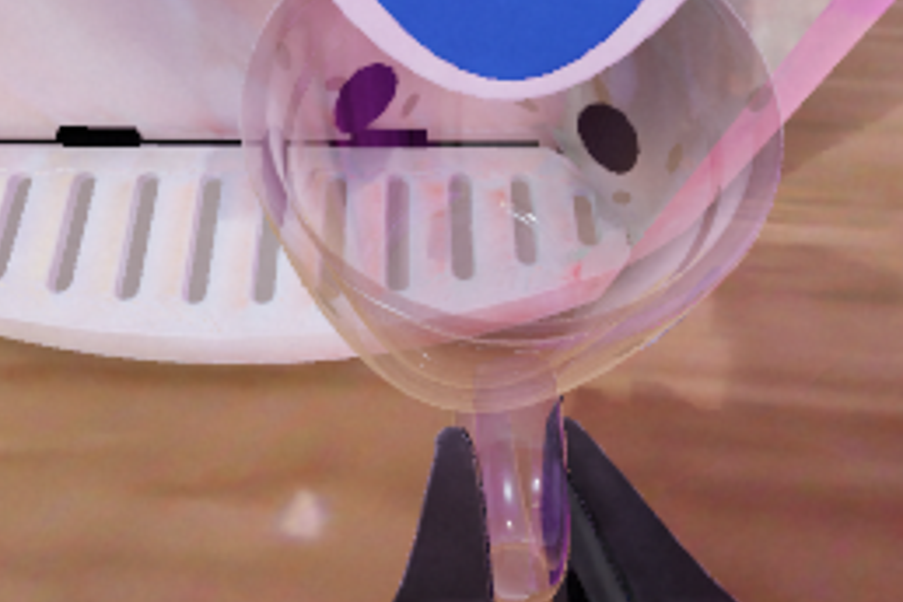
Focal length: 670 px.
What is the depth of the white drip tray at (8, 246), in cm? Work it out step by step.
Physical size ~ 5.6 cm
Edge pixels: (86, 353), (90, 147)
Size in the image = sqrt((90 - 86)**2 + (353 - 147)**2) = 206 px
Depth = focal length * physical size / size in the image = 670 * 5.6 / 206 = 18.2 cm
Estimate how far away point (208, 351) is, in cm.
17.5
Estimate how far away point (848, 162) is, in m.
0.226
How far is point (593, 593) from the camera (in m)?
0.070
